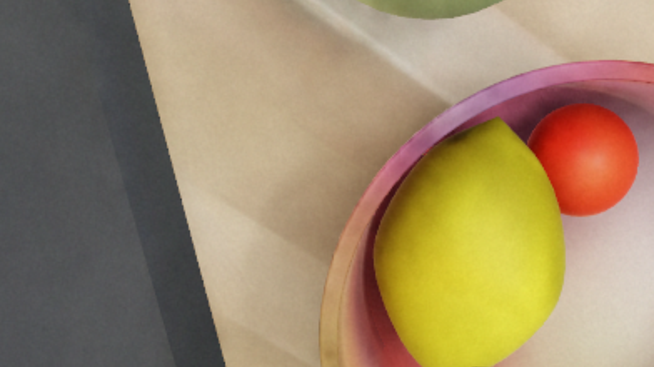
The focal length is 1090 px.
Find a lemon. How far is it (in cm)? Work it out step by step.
Pixel: (457, 271)
Opposite edges: (382, 295), (558, 207)
Size in pixels = sqrt((558 - 382)**2 + (295 - 207)**2) = 197 px
Real size ~ 4.6 cm
Distance = focal length * real size / size in pixels = 1090 * 4.6 / 197 = 25.5 cm
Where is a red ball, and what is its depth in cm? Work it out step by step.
Pixel: (603, 162)
Opposite edges: (563, 106), (613, 206)
Size in pixels = sqrt((613 - 563)**2 + (206 - 106)**2) = 112 px
Real size ~ 2.7 cm
Distance = focal length * real size / size in pixels = 1090 * 2.7 / 112 = 26.3 cm
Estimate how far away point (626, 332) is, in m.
0.304
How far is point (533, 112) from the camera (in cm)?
27.9
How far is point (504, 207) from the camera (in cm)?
24.7
